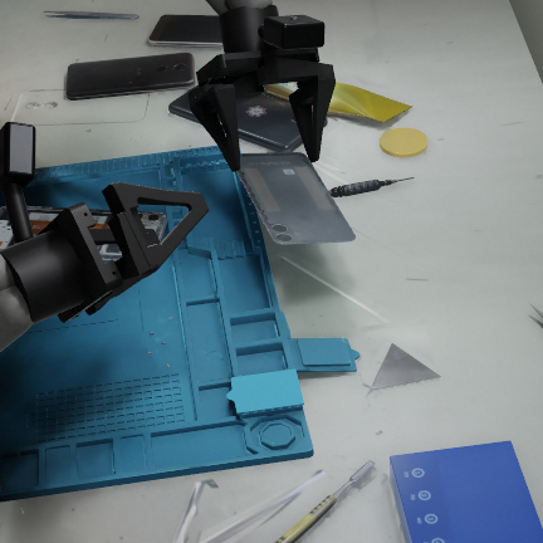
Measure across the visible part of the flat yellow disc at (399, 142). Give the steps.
True span ≈ 4.9 cm
Opposite edges: (379, 142), (427, 142)
Span in pixels = 427 - 379 = 48 px
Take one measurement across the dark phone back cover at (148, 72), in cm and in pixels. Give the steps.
True span ≈ 14.4 cm
Opposite edges: (66, 81), (194, 68)
Span in pixels = √((194 - 66)² + (81 - 68)²) = 129 px
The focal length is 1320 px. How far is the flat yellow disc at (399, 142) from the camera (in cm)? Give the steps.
Distance from the camera = focal length × true span / span in pixels = 1320 × 4.9 / 48 = 134.8 cm
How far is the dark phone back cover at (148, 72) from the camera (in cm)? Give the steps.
Distance from the camera = focal length × true span / span in pixels = 1320 × 14.4 / 129 = 147.3 cm
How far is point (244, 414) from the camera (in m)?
1.053
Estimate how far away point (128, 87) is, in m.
1.466
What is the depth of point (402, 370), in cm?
109.9
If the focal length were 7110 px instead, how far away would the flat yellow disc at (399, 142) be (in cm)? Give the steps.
Distance from the camera = focal length × true span / span in pixels = 7110 × 4.9 / 48 = 725.8 cm
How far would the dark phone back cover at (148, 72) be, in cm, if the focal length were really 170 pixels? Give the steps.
Distance from the camera = focal length × true span / span in pixels = 170 × 14.4 / 129 = 19.0 cm
